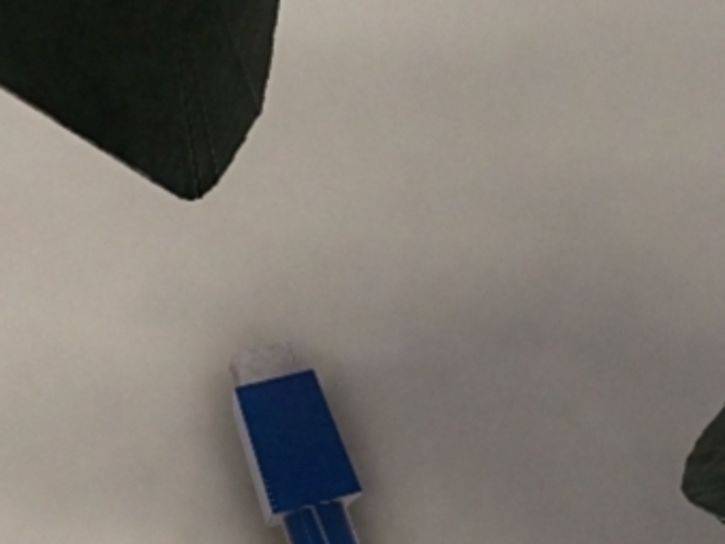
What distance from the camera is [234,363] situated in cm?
8.2

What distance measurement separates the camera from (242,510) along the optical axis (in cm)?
7.5

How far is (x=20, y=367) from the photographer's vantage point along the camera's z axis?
79mm

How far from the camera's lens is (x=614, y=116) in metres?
0.162

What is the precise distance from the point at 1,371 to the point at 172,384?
0.117 ft

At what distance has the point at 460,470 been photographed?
91 millimetres

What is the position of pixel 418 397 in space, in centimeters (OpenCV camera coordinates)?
(0.8, 2.6, 9.8)

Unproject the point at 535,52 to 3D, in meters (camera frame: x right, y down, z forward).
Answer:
(0.038, -0.053, 0.176)

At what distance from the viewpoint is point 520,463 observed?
95 millimetres

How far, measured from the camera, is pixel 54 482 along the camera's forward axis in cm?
6.8

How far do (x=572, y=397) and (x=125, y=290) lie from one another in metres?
0.089

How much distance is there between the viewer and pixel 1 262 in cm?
9.4

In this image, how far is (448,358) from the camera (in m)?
0.105

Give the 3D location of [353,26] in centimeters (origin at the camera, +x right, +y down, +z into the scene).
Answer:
(-0.9, -6.7, 17.3)
